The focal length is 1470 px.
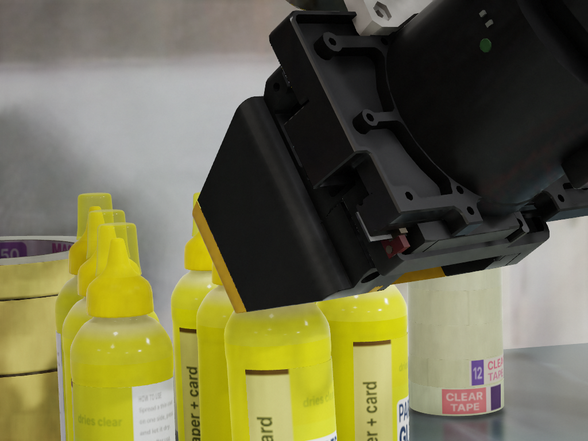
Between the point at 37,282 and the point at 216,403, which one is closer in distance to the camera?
the point at 216,403

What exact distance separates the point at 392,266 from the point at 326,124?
0.129ft

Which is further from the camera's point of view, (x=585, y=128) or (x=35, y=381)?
(x=35, y=381)

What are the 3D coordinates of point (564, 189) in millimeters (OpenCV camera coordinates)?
(76, -9, 409)

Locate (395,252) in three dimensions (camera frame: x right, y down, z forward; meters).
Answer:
(0.025, 0.008, 0.365)

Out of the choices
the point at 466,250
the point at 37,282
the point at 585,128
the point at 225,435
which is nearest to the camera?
the point at 585,128

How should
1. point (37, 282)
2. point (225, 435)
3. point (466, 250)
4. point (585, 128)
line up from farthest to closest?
point (37, 282) > point (225, 435) > point (466, 250) > point (585, 128)

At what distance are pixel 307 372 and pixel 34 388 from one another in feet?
0.814

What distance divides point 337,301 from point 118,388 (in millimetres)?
96

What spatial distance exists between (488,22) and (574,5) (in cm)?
2.3

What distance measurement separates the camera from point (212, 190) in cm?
41.2

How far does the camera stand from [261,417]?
0.439 metres

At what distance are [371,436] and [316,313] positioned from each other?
0.078 m

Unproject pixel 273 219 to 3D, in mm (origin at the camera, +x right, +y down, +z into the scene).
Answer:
(-6, 0, 394)

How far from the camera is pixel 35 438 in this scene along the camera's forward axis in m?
0.656

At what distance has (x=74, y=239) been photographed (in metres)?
0.739

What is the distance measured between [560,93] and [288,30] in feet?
0.227

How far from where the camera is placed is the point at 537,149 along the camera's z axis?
1.183 feet

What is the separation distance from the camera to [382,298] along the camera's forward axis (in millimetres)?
504

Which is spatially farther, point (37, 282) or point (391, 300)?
point (37, 282)

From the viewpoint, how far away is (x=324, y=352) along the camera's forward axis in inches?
17.48

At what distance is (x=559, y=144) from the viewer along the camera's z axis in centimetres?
36.0

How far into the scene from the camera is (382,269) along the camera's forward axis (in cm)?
36.9
